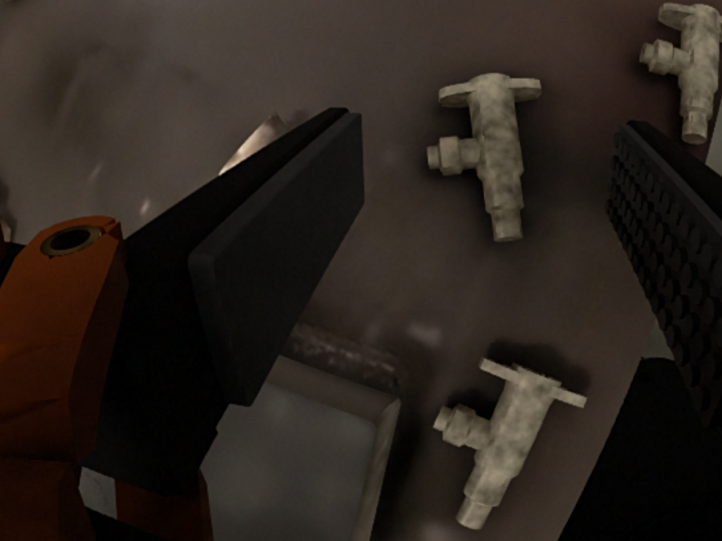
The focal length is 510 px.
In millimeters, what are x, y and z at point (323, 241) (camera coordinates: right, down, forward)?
(-6, -5, 84)

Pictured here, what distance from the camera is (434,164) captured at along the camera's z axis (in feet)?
0.486

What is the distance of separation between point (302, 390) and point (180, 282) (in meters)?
0.079

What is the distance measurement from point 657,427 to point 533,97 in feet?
1.558

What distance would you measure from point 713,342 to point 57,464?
5.9 cm

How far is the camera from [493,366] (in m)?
0.136

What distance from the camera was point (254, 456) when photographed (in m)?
0.118

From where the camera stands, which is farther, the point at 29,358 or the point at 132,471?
the point at 132,471

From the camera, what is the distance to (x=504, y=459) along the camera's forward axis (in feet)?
0.430

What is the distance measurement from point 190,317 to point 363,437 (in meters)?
0.073

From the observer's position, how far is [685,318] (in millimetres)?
54

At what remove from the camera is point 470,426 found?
0.445ft

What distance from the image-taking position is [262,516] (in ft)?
0.380

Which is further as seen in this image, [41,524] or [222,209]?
[222,209]

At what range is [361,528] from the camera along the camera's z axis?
12.4 cm

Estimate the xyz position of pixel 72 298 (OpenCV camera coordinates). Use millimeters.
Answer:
(-21, 3, 33)
